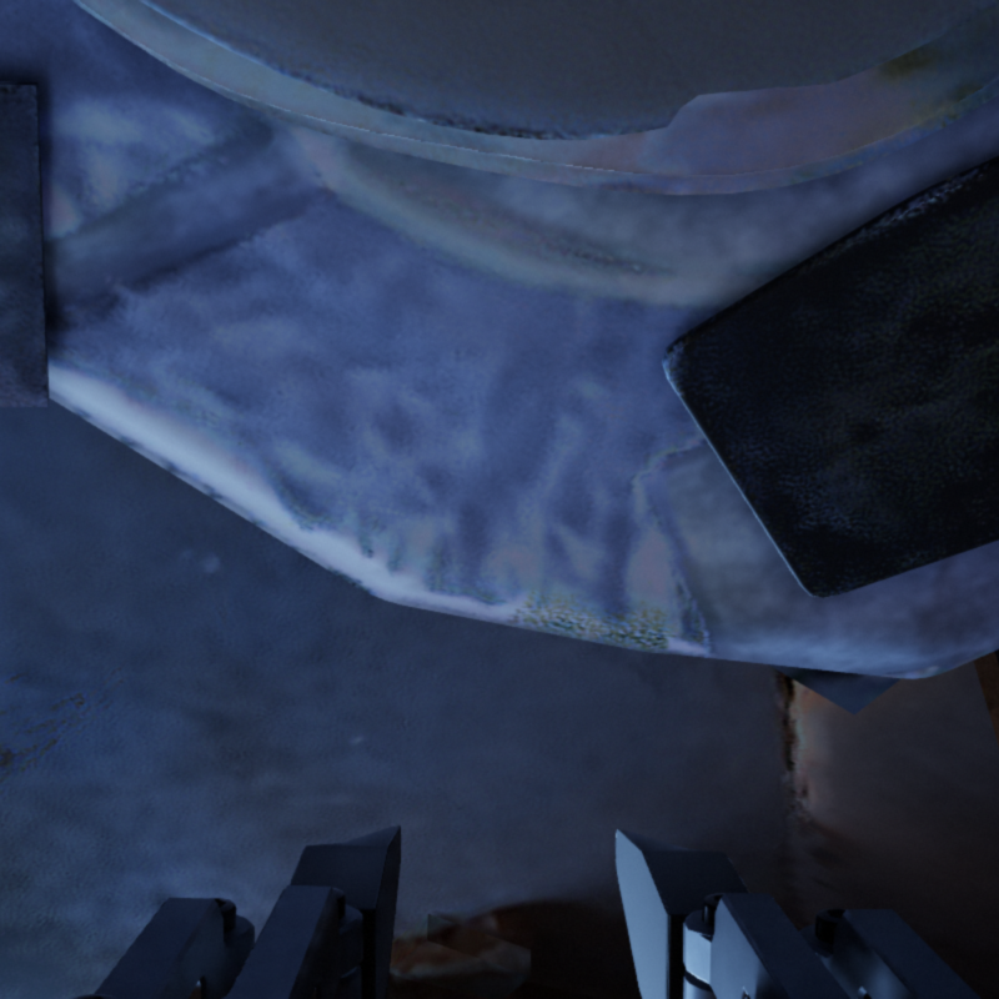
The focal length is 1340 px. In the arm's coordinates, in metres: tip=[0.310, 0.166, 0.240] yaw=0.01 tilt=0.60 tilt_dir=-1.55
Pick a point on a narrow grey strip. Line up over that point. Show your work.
Narrow grey strip: at (11, 359)
Where the gripper would land: (494, 314)
Offset right in the image ≈ -0.137 m
Offset up in the image ≈ -0.014 m
Image right, in the arm's axes = (cos(yaw), sin(yaw)) = (cos(0.01), sin(0.01)) = (1.000, 0.010)
Image up, in the arm's axes = (-sin(yaw), cos(yaw)) = (-0.010, 1.000)
Move = offset right × image right + offset up × image up = -0.137 × (1.000, 0.010) + (-0.014) × (-0.010, 1.000) = (-0.137, -0.015) m
New position = tip + move = (0.310, 0.166) + (-0.137, -0.015) = (0.173, 0.151) m
Length of the move = √((-0.137)² + (-0.015)²) = 0.138 m
Already lined up (within 0.02 m)? 0.138 ≥ 0.02, so no
